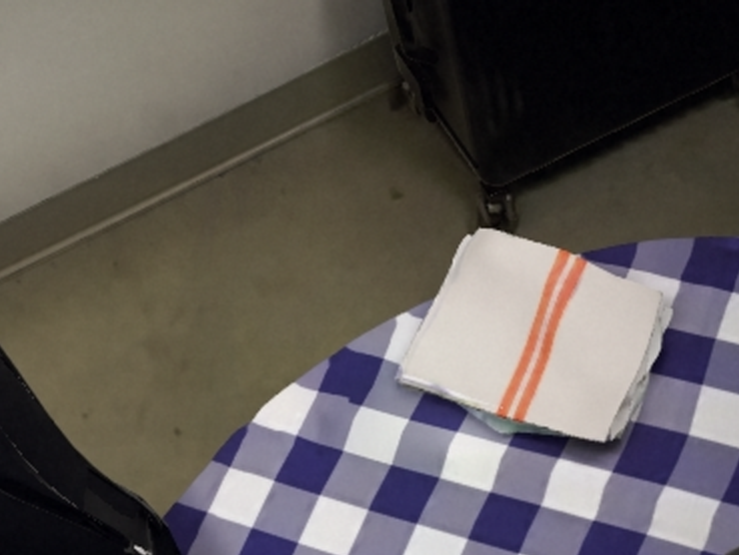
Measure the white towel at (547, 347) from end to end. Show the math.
Physical size ≈ 18.2 cm
Endpoints: (434, 299), (646, 390)
Size in pixels = √((646 − 434)² + (390 − 299)²) = 231 px
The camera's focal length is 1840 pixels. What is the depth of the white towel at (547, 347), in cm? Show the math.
Distance = focal length × physical size / size in pixels = 1840 × 18.2 / 231 = 145.0 cm
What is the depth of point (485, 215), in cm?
240.7
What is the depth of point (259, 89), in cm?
251.5
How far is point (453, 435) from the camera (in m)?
1.435
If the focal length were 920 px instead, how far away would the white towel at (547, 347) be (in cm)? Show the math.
Distance = focal length × physical size / size in pixels = 920 × 18.2 / 231 = 72.5 cm
